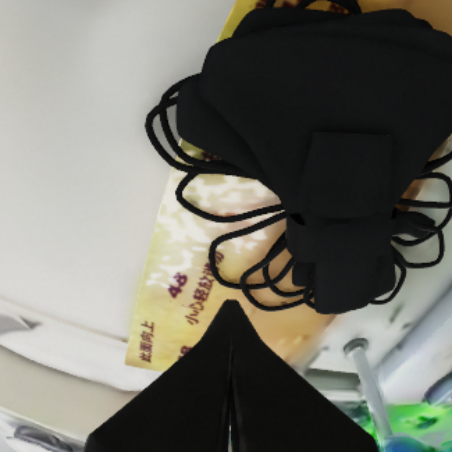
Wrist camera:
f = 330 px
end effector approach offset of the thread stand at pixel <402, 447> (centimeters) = 1.9
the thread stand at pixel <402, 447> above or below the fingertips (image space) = below
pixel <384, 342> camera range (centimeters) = 34.7
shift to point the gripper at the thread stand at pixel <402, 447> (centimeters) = right by 14.2, down by 18.8
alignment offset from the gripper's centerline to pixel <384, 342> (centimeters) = right by 17.6, down by 20.3
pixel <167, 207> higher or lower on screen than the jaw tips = higher
